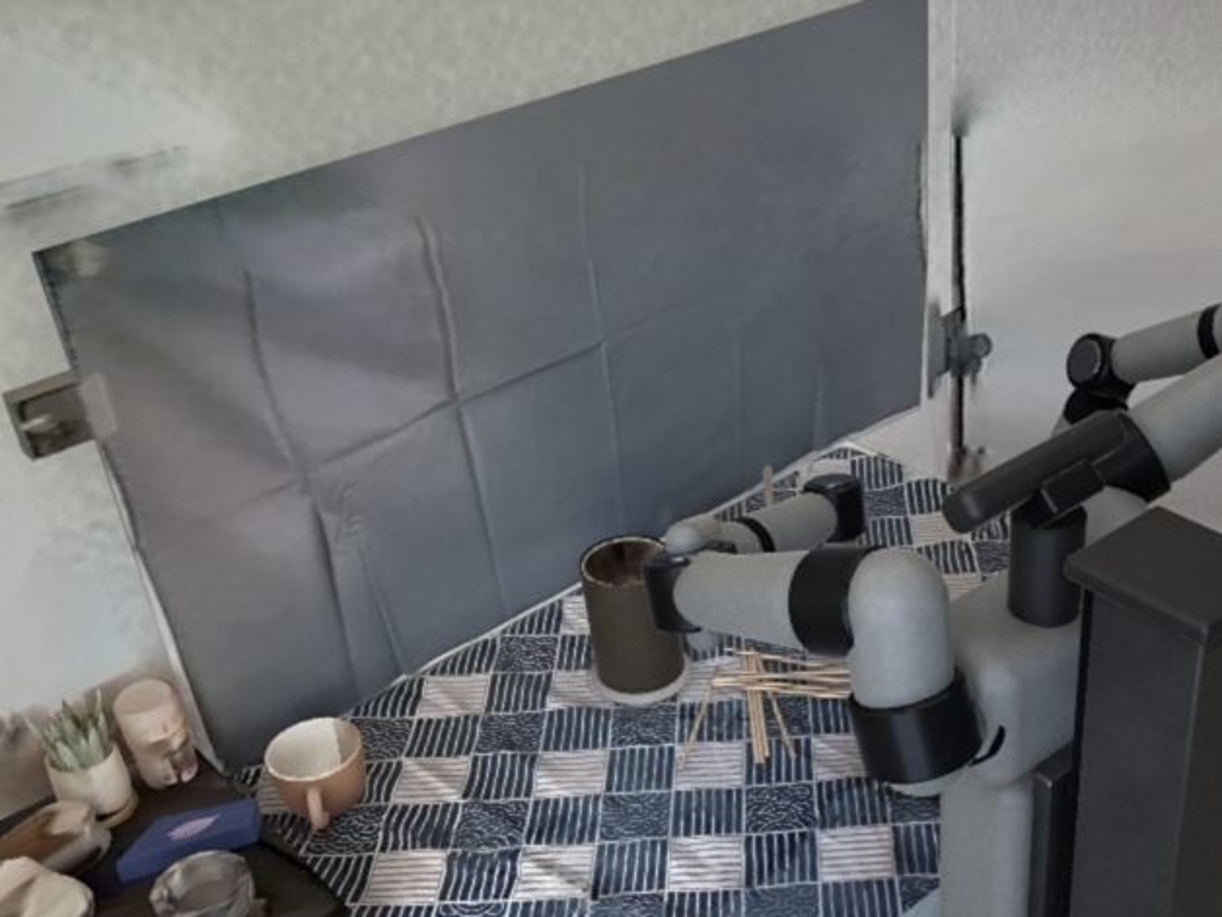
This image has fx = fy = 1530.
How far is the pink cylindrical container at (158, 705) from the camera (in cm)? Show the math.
Actual size ≈ 11.7 cm
Edges: (139, 681), (174, 786)
Size in the image = √((174 - 139)² + (786 - 681)²) = 111 px
Distance = focal length × actual size / size in the image = 1530 × 11.7 / 111 = 161.3 cm
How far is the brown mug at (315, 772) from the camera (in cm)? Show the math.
Actual size ≈ 9.8 cm
Edges: (278, 791), (363, 749)
Size in the image = √((363 - 278)² + (791 - 749)²) = 95 px
Distance = focal length × actual size / size in the image = 1530 × 9.8 / 95 = 157.8 cm
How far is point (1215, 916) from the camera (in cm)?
126.4
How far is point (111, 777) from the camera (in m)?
1.553
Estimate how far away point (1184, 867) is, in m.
1.185
